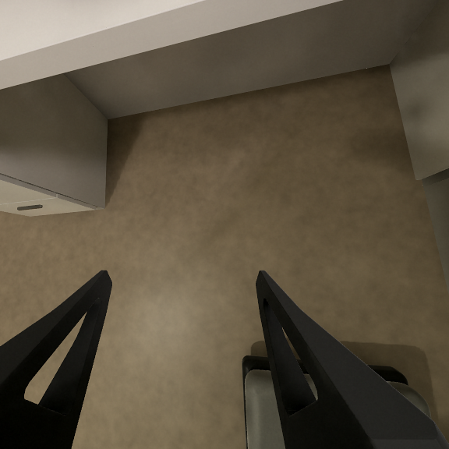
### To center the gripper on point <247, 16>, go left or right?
From the hand's current position, point <247, 16> is to the right.

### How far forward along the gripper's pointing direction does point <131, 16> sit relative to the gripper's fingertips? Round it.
Moving straight along its axis, the tool tip reaches the level of point <131, 16> after 0.19 m.

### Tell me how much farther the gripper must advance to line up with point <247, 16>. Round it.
Along the tool axis, point <247, 16> sits beyond the tool tip by 0.19 m.

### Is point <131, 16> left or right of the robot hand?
Horizontally, point <131, 16> is offset from the gripper to the left.

